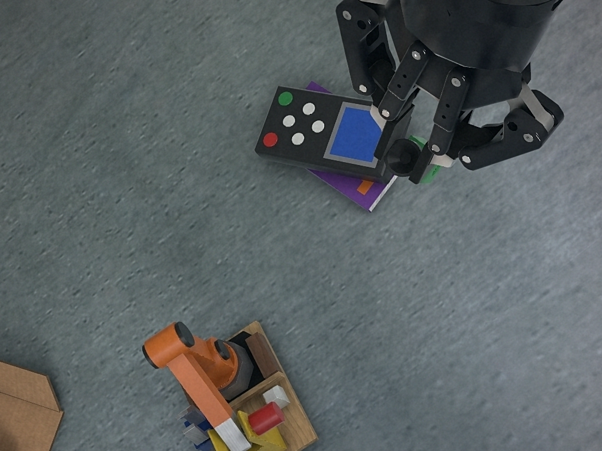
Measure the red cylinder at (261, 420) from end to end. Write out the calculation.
Actual span ≈ 2.4 cm
Edge pixels: (251, 427), (280, 409)
Span in the image = √((280 - 251)² + (427 - 409)²) = 34 px
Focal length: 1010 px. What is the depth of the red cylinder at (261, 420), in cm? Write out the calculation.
Distance = focal length × actual span / span in the image = 1010 × 2.4 / 34 = 71.3 cm
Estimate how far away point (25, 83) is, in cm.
95.2
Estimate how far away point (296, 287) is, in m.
0.777
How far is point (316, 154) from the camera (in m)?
0.778
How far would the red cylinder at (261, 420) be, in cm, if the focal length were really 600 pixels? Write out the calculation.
Distance = focal length × actual span / span in the image = 600 × 2.4 / 34 = 42.4 cm
